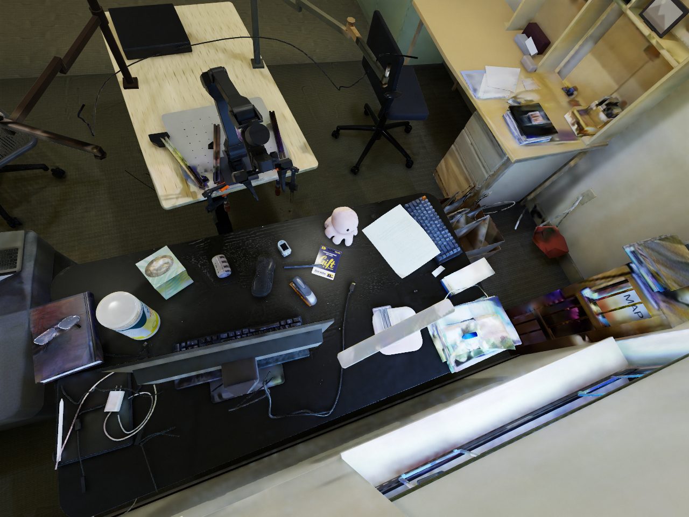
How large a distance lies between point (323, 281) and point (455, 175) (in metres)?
1.504

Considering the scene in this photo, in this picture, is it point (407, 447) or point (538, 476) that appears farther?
point (407, 447)

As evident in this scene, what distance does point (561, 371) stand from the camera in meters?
1.293

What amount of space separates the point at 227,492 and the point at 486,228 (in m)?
2.005

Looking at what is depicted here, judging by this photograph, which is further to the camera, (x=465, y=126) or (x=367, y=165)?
(x=367, y=165)

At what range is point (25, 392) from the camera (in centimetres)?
125.4

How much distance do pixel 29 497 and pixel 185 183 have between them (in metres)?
1.560

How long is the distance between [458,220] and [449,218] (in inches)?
2.88

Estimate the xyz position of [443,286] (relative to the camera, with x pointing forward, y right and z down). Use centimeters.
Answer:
(140.0, 42.7, 12.2)

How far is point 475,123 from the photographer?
203.4 cm

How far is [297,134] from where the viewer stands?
155.7cm

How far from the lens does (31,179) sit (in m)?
2.010

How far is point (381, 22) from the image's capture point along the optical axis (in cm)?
182.4

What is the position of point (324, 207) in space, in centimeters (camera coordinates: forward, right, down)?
(230.7, -14.3, -36.5)

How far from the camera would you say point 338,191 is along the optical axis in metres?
2.382

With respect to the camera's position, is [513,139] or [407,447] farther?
[513,139]

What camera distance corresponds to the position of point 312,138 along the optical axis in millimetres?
2536
